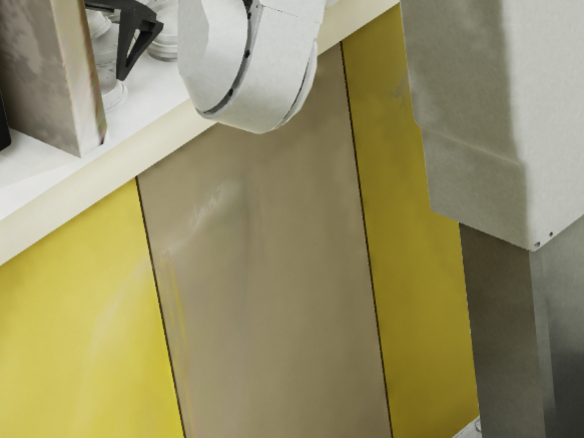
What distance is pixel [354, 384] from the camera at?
Approx. 3.34 m
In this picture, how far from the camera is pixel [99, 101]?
Approx. 2.84 m
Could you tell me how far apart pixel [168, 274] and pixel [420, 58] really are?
Approx. 0.38 m
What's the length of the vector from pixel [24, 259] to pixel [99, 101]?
Approx. 0.19 m
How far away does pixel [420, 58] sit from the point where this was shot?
Approx. 2.90 m
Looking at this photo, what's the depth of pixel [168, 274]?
Approx. 3.02 m
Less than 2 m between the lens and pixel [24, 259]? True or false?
False
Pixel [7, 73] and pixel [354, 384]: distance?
Approx. 0.71 m
